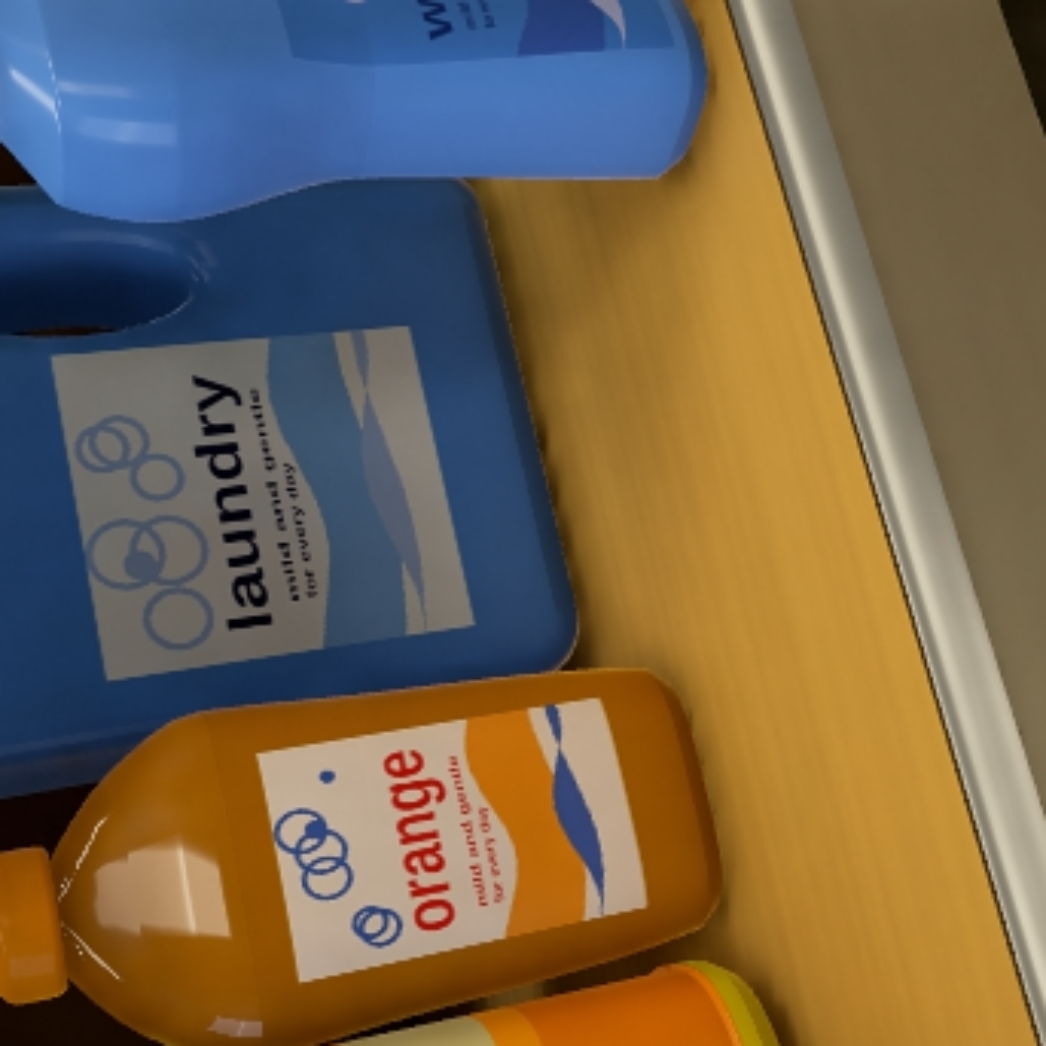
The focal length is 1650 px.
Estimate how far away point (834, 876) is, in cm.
38.6
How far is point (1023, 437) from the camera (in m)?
0.34
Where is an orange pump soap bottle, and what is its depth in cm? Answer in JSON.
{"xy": [208, 937], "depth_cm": 38.9}
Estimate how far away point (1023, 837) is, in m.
0.32
